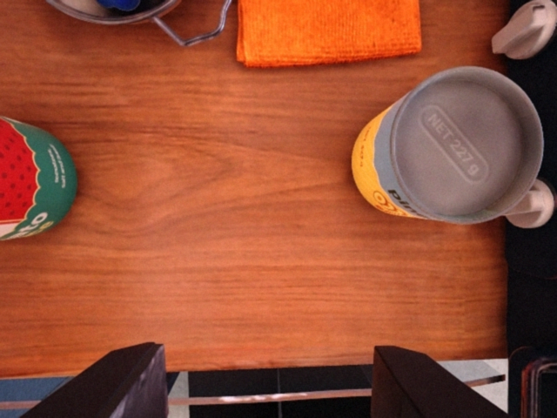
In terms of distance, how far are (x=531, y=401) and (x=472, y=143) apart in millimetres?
130

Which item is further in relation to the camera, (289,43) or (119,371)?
(289,43)

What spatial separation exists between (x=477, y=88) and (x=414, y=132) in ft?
0.111

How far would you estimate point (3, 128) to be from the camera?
0.421 feet

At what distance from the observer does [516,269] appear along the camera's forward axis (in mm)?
167

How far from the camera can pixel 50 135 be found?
0.531ft

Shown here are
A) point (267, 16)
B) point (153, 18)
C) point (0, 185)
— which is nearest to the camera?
point (0, 185)

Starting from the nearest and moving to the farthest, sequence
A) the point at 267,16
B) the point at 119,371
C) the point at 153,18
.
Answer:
the point at 119,371 → the point at 153,18 → the point at 267,16

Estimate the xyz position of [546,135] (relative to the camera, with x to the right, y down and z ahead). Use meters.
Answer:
(0.137, -0.038, 0.148)

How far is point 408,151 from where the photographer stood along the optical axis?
0.126 metres

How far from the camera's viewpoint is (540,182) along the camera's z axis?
5.81 inches

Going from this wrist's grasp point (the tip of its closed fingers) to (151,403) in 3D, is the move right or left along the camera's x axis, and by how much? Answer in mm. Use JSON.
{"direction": "left", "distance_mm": 26}

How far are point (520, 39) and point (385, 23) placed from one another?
0.227 feet

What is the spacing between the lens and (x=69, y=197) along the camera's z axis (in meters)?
0.162

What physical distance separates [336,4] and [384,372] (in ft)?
0.594

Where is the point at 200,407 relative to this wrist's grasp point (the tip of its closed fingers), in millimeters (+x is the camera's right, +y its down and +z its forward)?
(-183, 428, 611)

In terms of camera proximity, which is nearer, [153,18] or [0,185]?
[0,185]

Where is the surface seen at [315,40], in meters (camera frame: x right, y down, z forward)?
(0.021, -0.095, 0.163)

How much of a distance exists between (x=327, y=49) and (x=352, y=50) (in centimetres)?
1.5

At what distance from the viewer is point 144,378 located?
2.40 inches

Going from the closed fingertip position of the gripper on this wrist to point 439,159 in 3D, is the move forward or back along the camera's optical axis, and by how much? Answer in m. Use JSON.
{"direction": "forward", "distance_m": 0.051}

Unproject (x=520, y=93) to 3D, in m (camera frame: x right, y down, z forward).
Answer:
(0.100, -0.048, 0.119)

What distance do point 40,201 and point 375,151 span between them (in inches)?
6.49

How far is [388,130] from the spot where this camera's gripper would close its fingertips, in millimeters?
102

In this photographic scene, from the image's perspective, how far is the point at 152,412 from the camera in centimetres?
6.5

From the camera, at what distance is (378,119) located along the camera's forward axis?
14.7 cm

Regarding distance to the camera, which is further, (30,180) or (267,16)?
(267,16)
